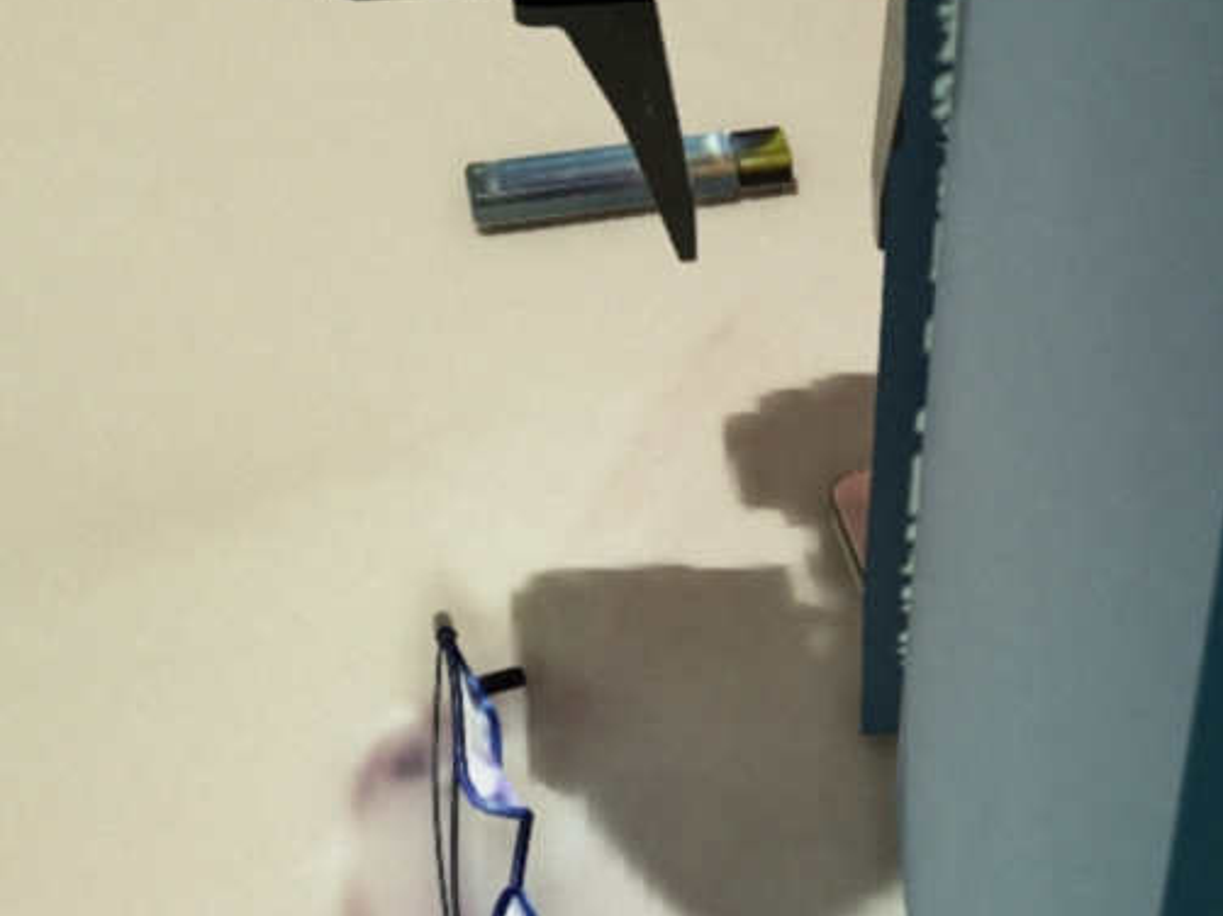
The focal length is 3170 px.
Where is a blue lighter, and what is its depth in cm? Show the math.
Location: (503, 200)
Edge pixels: (553, 153), (561, 214)
Size in pixels = sqrt((561 - 553)^2 + (214 - 153)^2) = 62 px
True size ≈ 1.7 cm
Distance = focal length * true size / size in pixels = 3170 * 1.7 / 62 = 86.9 cm
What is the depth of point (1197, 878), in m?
0.406
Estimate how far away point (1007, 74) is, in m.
0.540
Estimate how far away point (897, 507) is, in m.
0.693
